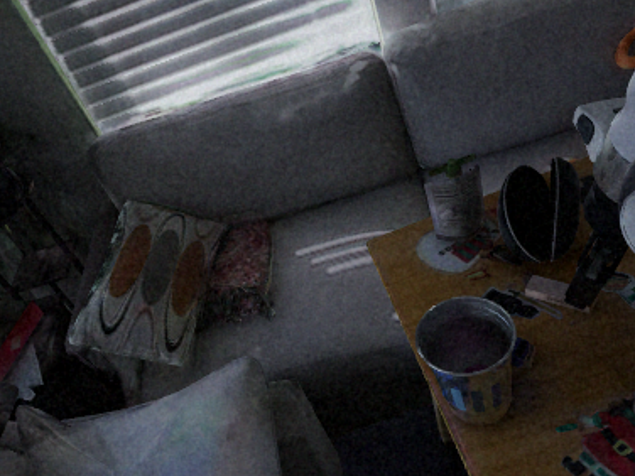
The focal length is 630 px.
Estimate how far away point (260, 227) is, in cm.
184.1
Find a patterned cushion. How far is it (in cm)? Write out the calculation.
Location: (164, 275)
Opposite edges: (101, 268), (202, 297)
Apparent size = sqrt((202 - 101)^2 + (297 - 268)^2) = 105 px
True size: about 27.6 cm
Distance = focal length * true size / apparent size = 630 * 27.6 / 105 = 165.6 cm
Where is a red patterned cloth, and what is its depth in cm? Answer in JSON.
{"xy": [249, 240], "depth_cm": 182.0}
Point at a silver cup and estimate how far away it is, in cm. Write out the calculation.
Location: (456, 346)
Opposite edges: (459, 416), (469, 295)
Apparent size = sqrt((469 - 459)^2 + (416 - 295)^2) = 121 px
True size: about 13.3 cm
Distance = focal length * true size / apparent size = 630 * 13.3 / 121 = 69.2 cm
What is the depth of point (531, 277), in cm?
80.2
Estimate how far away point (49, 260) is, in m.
2.21
